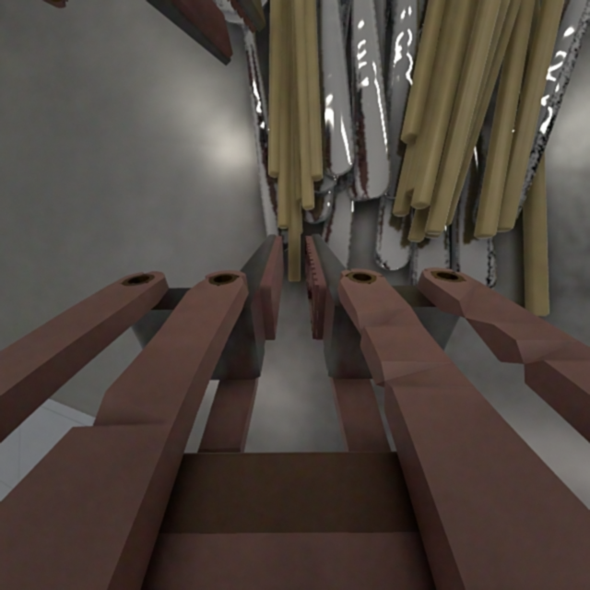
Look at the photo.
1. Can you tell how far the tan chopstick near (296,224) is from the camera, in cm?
Depth: 11.2 centimeters.
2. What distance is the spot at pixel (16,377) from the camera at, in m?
Roughly 0.022 meters from the viewpoint.
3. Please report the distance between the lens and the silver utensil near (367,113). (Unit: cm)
I'd estimate 9.6 centimeters.
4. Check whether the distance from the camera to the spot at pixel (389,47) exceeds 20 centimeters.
Nope.
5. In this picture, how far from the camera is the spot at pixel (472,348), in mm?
About 102 millimeters.
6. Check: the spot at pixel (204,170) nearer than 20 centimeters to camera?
Yep.
